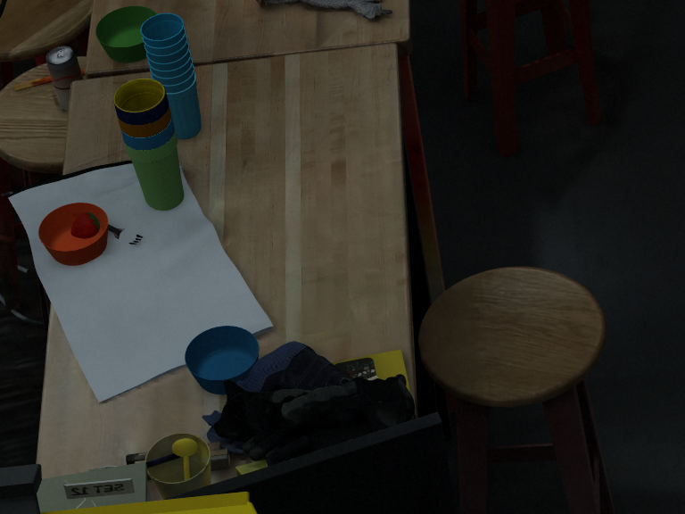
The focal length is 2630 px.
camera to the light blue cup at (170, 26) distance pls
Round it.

4.5 m

